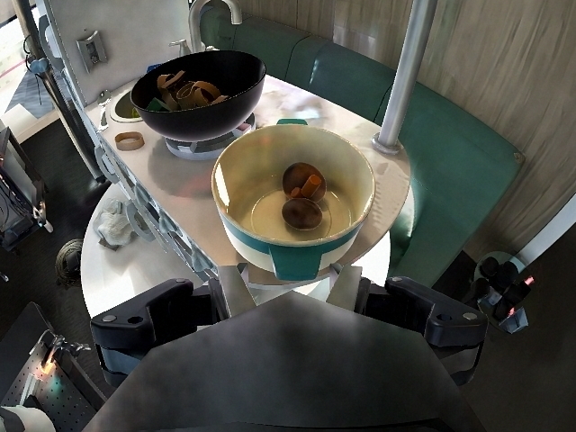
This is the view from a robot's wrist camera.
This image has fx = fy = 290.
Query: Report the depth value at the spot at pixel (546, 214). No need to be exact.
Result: The camera is 100 centimeters from the spot at pixel (546, 214).
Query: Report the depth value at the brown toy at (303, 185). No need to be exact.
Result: The camera is 25 centimeters from the brown toy at (303, 185).
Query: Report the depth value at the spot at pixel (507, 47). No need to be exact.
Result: The camera is 81 centimeters from the spot at pixel (507, 47).
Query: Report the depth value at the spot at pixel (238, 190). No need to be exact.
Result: The camera is 27 centimeters from the spot at pixel (238, 190).
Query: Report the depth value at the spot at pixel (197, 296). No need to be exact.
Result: The camera is 12 centimeters from the spot at pixel (197, 296).
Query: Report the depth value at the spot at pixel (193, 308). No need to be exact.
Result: The camera is 12 centimeters from the spot at pixel (193, 308).
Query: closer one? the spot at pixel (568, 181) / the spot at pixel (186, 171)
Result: The spot at pixel (186, 171) sits closer.
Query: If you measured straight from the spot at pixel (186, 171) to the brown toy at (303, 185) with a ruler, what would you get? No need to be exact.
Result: 16 centimeters or so.
